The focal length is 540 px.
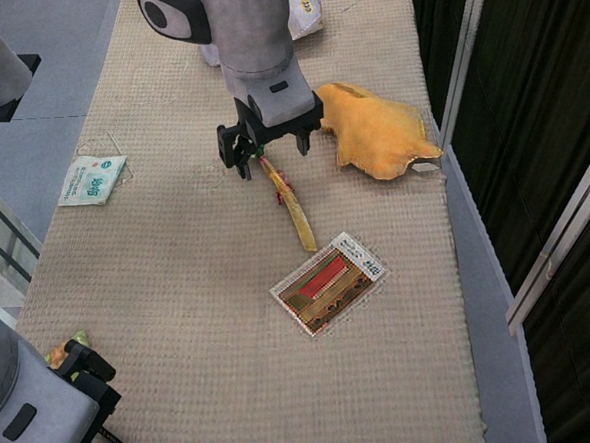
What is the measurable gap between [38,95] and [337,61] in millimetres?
1500

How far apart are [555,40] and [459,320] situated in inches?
23.22

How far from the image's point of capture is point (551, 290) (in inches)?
43.98

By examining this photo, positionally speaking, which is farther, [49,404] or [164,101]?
[164,101]

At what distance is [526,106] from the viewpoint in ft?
3.658

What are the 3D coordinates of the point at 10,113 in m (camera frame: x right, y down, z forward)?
(-0.512, -0.194, 0.970)

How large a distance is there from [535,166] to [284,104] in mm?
725

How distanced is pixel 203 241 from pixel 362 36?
1.689ft

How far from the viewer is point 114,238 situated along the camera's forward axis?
803 mm

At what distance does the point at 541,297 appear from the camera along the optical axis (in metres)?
1.173

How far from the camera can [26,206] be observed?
1.739m

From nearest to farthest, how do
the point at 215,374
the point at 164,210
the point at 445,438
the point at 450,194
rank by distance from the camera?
1. the point at 445,438
2. the point at 215,374
3. the point at 164,210
4. the point at 450,194

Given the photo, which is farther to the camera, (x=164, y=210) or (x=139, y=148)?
(x=139, y=148)

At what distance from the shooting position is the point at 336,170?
841 mm

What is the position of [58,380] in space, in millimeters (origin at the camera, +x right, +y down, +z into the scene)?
(-150, 101, 342)

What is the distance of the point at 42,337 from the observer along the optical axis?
2.365 ft

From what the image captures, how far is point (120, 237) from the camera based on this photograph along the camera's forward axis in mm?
803
